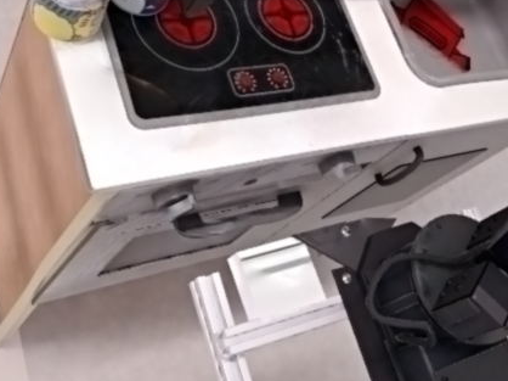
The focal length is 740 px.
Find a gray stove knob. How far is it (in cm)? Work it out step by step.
Position in the image: (164, 200)
Edge pixels: (155, 209), (194, 190)
Apparent span = √((194 − 155)² + (209 − 190)²) = 43 px
Real span ≈ 3.9 cm
Depth = focal length × real span / apparent span = 740 × 3.9 / 43 = 67.1 cm
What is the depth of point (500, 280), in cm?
52.6
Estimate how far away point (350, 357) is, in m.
1.380
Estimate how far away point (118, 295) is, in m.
1.249
